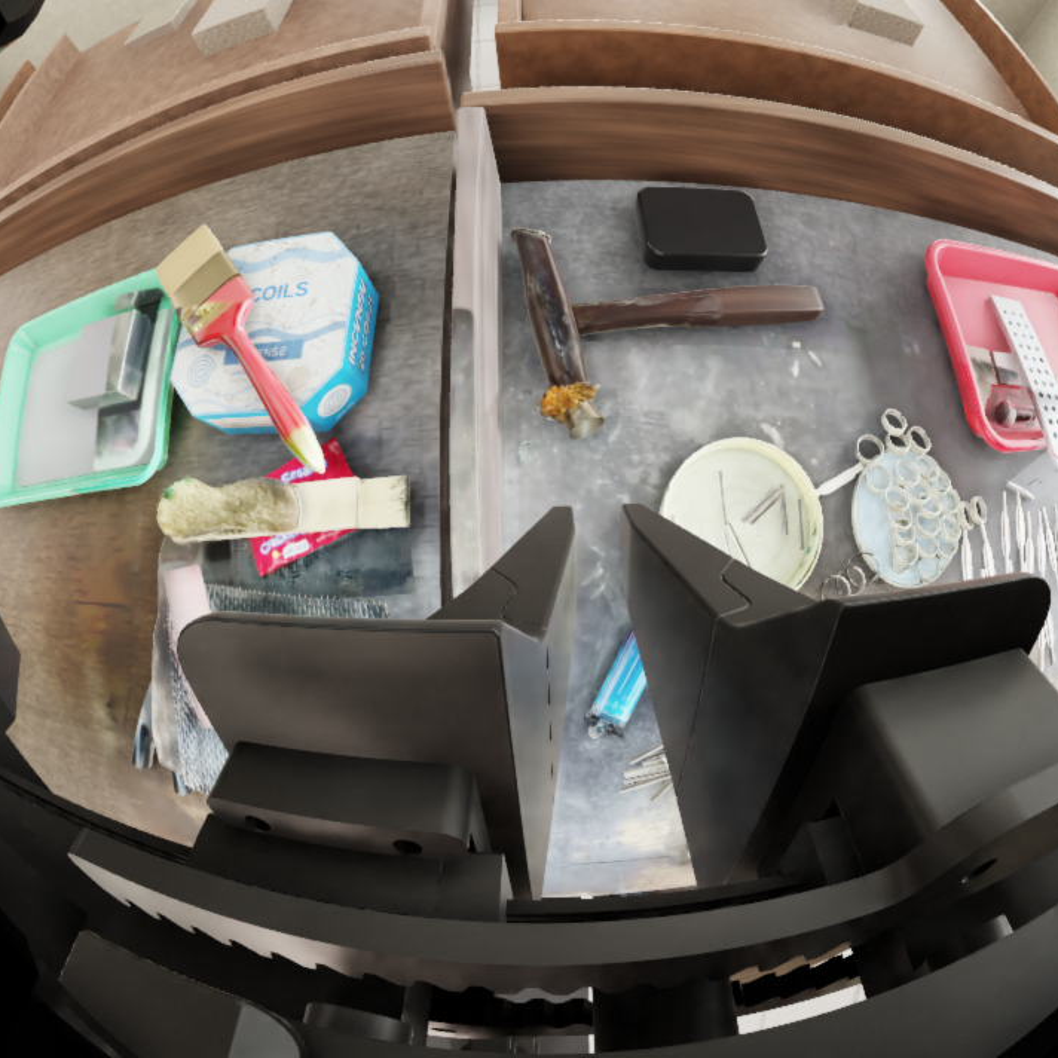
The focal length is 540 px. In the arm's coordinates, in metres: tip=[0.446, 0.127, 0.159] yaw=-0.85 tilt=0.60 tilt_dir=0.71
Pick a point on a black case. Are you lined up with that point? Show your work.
Black case: pixel (676, 219)
Where the gripper would land, going straight down: (567, 565)
Error right in the picture ≈ 0.086 m
Error up in the picture ≈ 0.234 m
Picture right, in the arm's axes = (cos(yaw), sin(yaw)) = (cos(-0.85), sin(-0.85)) = (0.660, -0.751)
Picture up, in the arm's axes = (-sin(yaw), cos(yaw)) = (0.751, 0.660)
Move = error right × picture right + error up × picture up = 0.086 × (0.660, -0.751) + 0.234 × (0.751, 0.660) = (0.232, 0.090) m
Goal = tip + move = (0.446, 0.127) + (0.232, 0.090) = (0.678, 0.217) m
Distance to move = √(0.232² + 0.090²) = 0.249 m
Lined up (within 0.02 m)? 0.249 ≥ 0.02, so no
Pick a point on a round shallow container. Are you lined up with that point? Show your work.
Round shallow container: pixel (745, 459)
Where the gripper would land, going straight down: (567, 565)
Error right in the picture ≈ 0.117 m
Error up in the picture ≈ 0.062 m
Picture right, in the arm's axes = (cos(yaw), sin(yaw)) = (cos(-0.85), sin(-0.85)) = (0.660, -0.751)
Picture up, in the arm's axes = (-sin(yaw), cos(yaw)) = (0.751, 0.660)
Move = error right × picture right + error up × picture up = 0.117 × (0.660, -0.751) + 0.062 × (0.751, 0.660) = (0.124, -0.047) m
Goal = tip + move = (0.446, 0.127) + (0.124, -0.047) = (0.570, 0.080) m
Distance to move = √(0.124² + (-0.047)²) = 0.133 m
Lined up (within 0.02 m)? 0.133 ≥ 0.02, so no
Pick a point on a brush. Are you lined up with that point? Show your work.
Brush: pixel (280, 502)
Where the gripper would land, going straight down: (567, 565)
Error right in the picture ≈ -0.161 m
Error up in the picture ≈ 0.034 m
Picture right, in the arm's axes = (cos(yaw), sin(yaw)) = (cos(-0.85), sin(-0.85)) = (0.660, -0.751)
Picture up, in the arm's axes = (-sin(yaw), cos(yaw)) = (0.751, 0.660)
Move = error right × picture right + error up × picture up = -0.161 × (0.660, -0.751) + 0.034 × (0.751, 0.660) = (-0.081, 0.143) m
Goal = tip + move = (0.446, 0.127) + (-0.081, 0.143) = (0.365, 0.270) m
Distance to move = √((-0.081)² + 0.143²) = 0.164 m
Lined up (within 0.02 m)? 0.164 ≥ 0.02, so no
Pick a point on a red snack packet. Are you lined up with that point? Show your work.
Red snack packet: pixel (296, 544)
Where the gripper would land, going straight down: (567, 565)
Error right in the picture ≈ -0.161 m
Error up in the picture ≈ 0.012 m
Picture right, in the arm's axes = (cos(yaw), sin(yaw)) = (cos(-0.85), sin(-0.85)) = (0.660, -0.751)
Picture up, in the arm's axes = (-sin(yaw), cos(yaw)) = (0.751, 0.660)
Move = error right × picture right + error up × picture up = -0.161 × (0.660, -0.751) + 0.012 × (0.751, 0.660) = (-0.097, 0.129) m
Goal = tip + move = (0.446, 0.127) + (-0.097, 0.129) = (0.349, 0.256) m
Distance to move = √((-0.097)² + 0.129²) = 0.161 m
Lined up (within 0.02 m)? 0.161 ≥ 0.02, so no
